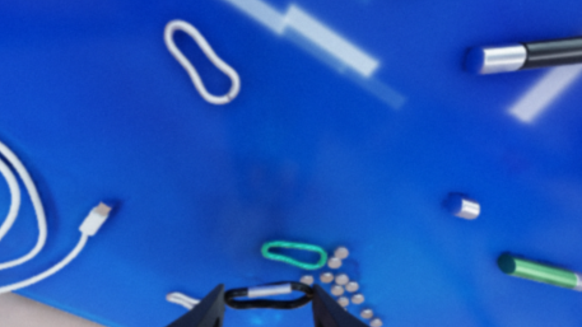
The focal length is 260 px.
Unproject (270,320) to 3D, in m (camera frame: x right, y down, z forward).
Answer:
(-0.019, 0.123, 0.218)

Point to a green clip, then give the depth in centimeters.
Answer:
[325,256], 18.1 centimeters

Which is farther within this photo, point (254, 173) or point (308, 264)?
point (308, 264)

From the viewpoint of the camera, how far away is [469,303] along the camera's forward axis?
21.9cm

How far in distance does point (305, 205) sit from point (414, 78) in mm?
93

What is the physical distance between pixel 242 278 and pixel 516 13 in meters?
0.216

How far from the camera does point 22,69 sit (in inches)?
4.50

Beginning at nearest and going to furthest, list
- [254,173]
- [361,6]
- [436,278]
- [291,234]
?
[361,6]
[254,173]
[291,234]
[436,278]

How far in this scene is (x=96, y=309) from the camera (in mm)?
203

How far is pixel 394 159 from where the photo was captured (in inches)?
6.05

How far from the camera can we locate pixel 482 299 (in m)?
0.217

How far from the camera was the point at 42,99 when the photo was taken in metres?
0.122

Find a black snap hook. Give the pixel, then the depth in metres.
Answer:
(246, 292), 0.133 metres

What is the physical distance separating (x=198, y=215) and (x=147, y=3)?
120mm

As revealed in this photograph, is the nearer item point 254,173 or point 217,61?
point 217,61

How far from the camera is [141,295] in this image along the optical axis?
0.648 ft

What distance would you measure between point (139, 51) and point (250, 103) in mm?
59

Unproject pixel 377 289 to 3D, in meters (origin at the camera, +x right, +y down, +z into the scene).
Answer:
(0.061, 0.091, 0.206)

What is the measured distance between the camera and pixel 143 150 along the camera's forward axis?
0.140 metres

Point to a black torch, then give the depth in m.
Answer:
(518,56), 0.118 m
